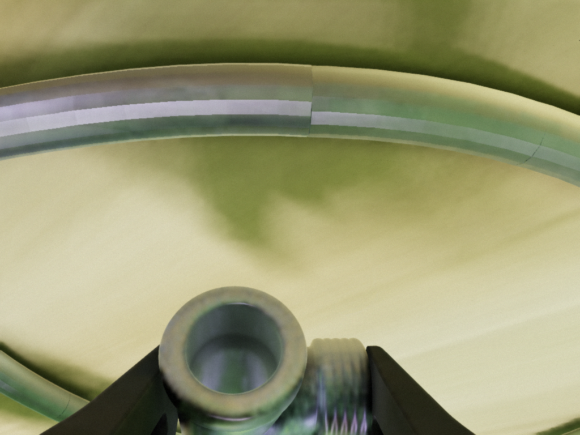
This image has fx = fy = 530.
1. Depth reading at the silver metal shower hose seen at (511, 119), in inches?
4.4 inches.
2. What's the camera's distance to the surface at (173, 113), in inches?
4.1 inches.
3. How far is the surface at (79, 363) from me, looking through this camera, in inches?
10.0 inches.
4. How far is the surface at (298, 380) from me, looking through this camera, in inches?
3.6 inches.
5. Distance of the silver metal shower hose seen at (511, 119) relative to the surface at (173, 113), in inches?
2.7 inches.
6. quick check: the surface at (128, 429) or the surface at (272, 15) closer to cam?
The surface at (128, 429).
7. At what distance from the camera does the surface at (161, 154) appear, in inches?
5.9 inches.
